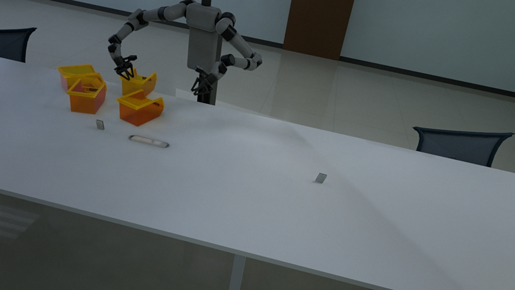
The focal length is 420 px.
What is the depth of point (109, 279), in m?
2.314
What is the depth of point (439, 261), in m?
1.718
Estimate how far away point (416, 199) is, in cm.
208.6
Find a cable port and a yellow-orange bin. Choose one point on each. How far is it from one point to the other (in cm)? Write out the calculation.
Cable port: at (143, 141), depth ~ 216.9 cm
Yellow-orange bin: at (142, 110), depth ~ 227.4 cm
Offset in the image plane ~ 16.9 cm
Depth offset = 227.4 - 216.9 = 10.5 cm
Distance = sqrt(offset in the image plane**2 + depth offset**2) = sqrt(16.9**2 + 10.5**2) = 19.9 cm
